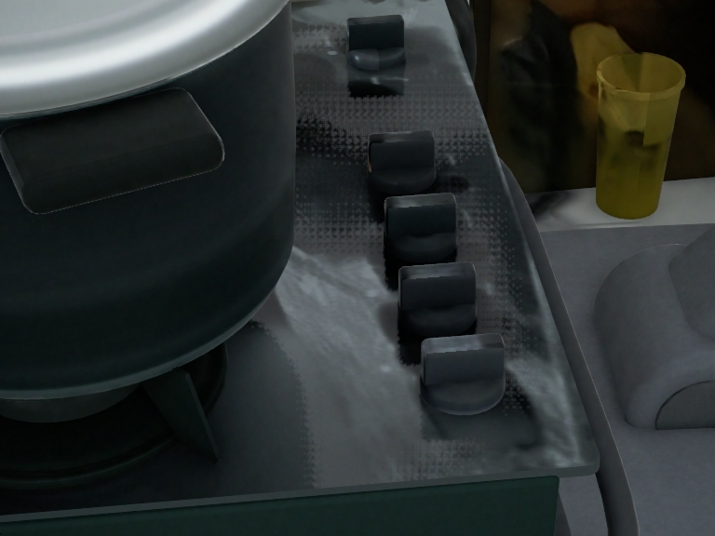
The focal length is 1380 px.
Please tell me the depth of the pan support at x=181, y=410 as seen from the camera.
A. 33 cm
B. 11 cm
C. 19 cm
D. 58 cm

D. 58 cm

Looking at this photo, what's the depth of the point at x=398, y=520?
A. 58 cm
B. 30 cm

A. 58 cm

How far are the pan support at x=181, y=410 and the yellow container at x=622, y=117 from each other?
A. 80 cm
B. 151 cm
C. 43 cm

B. 151 cm

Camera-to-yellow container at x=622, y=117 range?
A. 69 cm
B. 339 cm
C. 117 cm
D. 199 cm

D. 199 cm

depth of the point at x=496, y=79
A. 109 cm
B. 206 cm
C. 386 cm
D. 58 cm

B. 206 cm

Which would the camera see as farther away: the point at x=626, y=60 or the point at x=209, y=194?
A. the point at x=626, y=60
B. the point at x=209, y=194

A. the point at x=626, y=60

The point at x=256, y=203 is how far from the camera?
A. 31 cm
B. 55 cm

B. 55 cm

